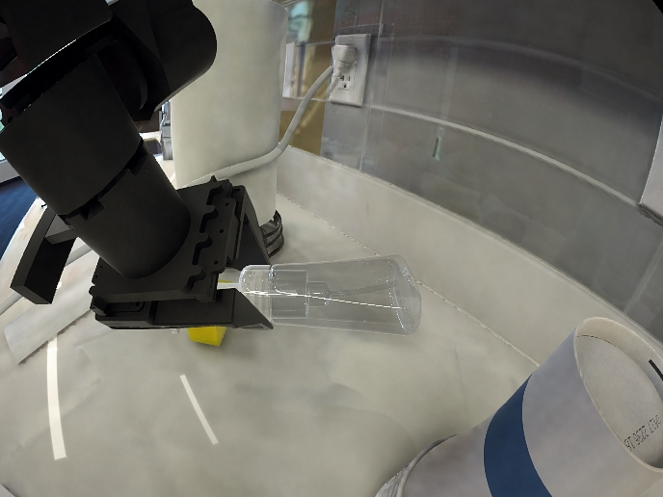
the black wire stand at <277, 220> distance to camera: 44.9 cm.
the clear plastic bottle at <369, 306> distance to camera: 19.9 cm.
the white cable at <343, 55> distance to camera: 35.0 cm.
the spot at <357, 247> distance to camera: 44.6 cm.
